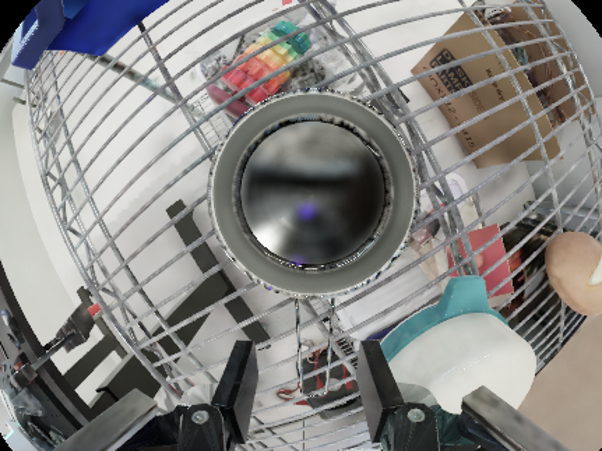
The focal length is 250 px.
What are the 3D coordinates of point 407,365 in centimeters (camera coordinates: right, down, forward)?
(6.0, 7.8, 11.5)

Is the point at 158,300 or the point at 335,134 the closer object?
the point at 335,134

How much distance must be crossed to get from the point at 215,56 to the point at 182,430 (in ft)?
2.361

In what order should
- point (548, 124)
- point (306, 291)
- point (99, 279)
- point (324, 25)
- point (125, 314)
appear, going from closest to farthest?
point (306, 291), point (324, 25), point (125, 314), point (548, 124), point (99, 279)

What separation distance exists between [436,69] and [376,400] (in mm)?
177

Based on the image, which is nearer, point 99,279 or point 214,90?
point 214,90

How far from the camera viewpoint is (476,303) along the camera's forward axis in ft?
0.405

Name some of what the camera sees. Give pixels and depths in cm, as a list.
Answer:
- brown bread loaf (571,254): 10.1 cm
- round metal container (316,155): 13.0 cm

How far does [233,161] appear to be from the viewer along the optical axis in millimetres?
122

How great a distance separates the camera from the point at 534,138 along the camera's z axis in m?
0.457

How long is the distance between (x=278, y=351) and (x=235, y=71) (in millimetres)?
987

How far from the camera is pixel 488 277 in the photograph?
1.009 feet

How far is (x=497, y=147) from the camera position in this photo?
631mm

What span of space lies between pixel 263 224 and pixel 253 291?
2.693ft

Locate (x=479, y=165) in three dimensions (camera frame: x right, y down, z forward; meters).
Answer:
(0.701, -0.251, 0.784)

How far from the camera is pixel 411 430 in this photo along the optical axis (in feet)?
0.137

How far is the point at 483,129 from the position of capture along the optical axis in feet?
2.096

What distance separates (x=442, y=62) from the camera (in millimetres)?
588
